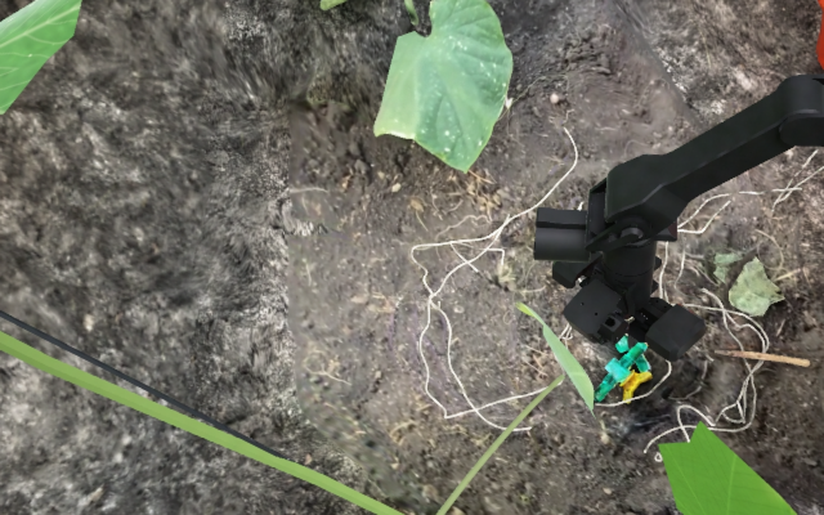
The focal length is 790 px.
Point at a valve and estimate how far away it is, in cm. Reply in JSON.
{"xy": [631, 377], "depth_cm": 105.6}
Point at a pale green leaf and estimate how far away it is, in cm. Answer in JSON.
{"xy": [755, 285], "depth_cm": 110.5}
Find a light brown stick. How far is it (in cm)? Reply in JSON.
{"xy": [777, 359], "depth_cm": 102.8}
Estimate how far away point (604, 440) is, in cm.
102.5
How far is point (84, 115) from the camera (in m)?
1.279
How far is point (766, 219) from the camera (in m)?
1.159
